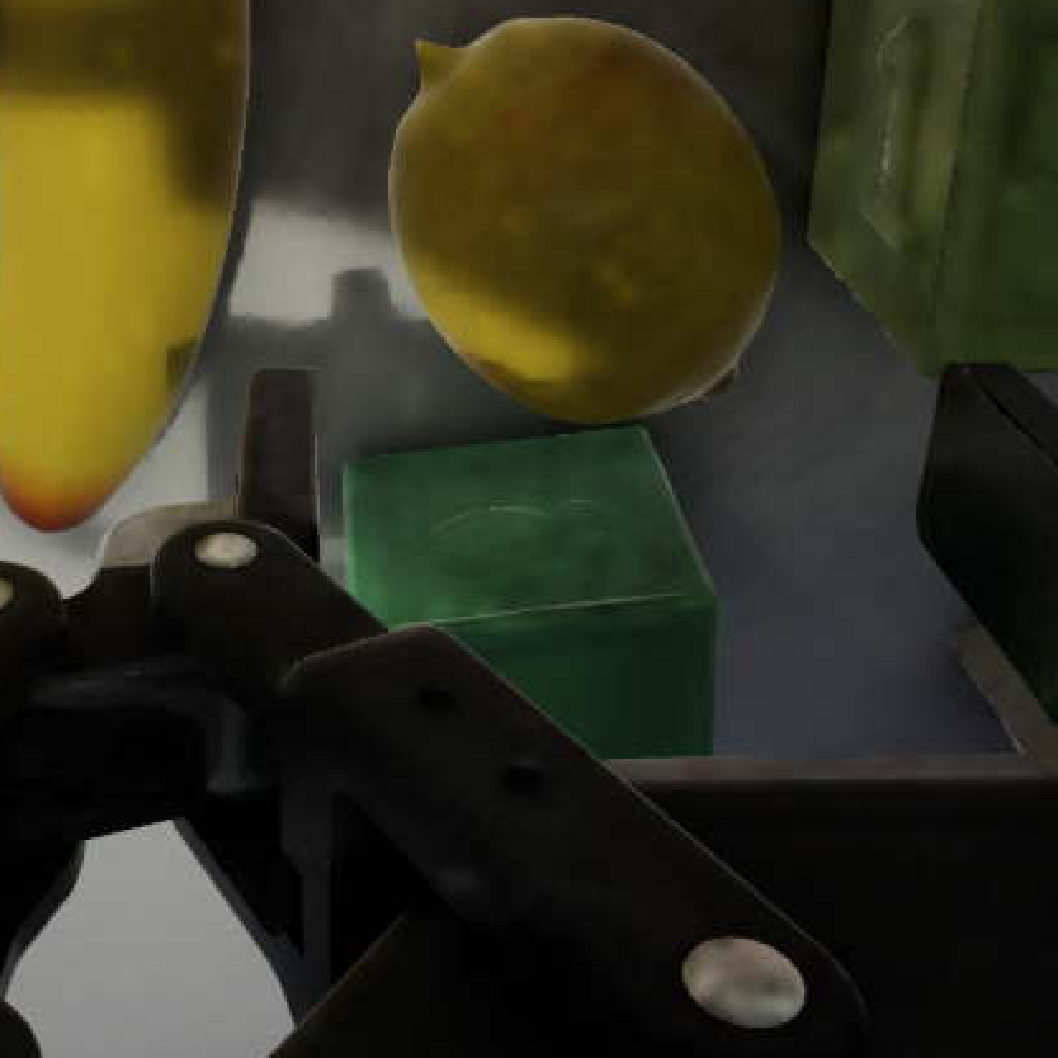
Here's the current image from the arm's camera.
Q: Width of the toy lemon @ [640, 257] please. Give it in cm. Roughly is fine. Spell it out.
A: five centimetres
